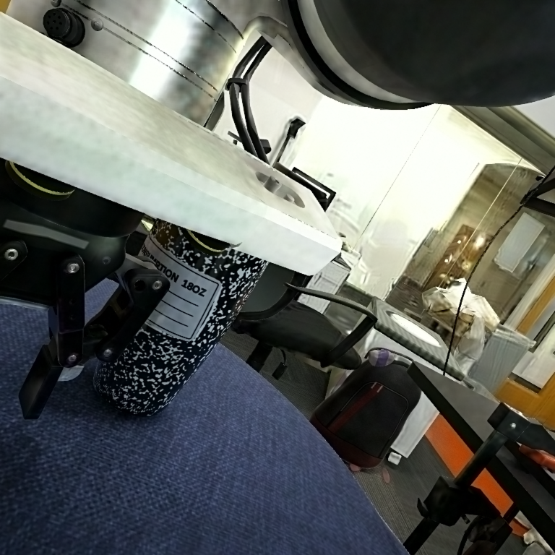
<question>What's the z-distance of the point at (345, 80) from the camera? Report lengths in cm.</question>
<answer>18.8 centimetres</answer>
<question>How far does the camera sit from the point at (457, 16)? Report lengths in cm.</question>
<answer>11.1 centimetres</answer>
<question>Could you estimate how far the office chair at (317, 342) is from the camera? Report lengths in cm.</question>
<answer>170.6 centimetres</answer>
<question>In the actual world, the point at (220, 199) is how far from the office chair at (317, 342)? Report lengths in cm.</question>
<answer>158.6 centimetres</answer>
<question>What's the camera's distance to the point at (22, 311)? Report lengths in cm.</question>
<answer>40.1 centimetres</answer>
